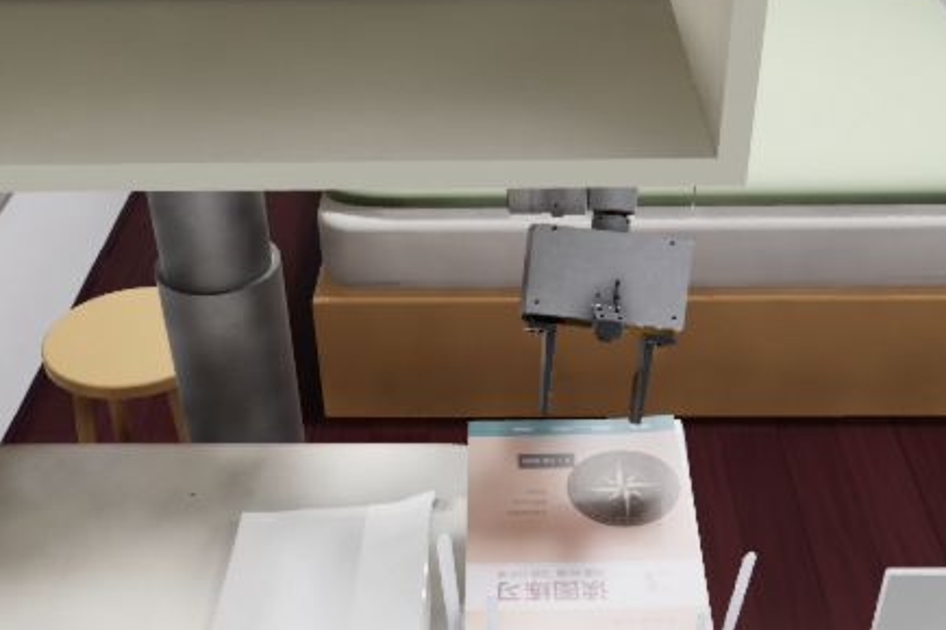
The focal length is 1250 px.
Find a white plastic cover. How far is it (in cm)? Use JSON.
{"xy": [294, 596], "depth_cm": 121.0}
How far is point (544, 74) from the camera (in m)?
0.812
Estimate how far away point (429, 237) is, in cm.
242.7
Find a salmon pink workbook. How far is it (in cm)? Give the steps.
Pixel: (586, 494)
Opposite edges: (468, 536), (693, 529)
Size in the image = sqrt((693 - 468)^2 + (536 - 529)^2) = 225 px
Actual size ≈ 20.7 cm
Depth = focal length * actual size / size in the image = 1250 * 20.7 / 225 = 115.0 cm
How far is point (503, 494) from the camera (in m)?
1.192
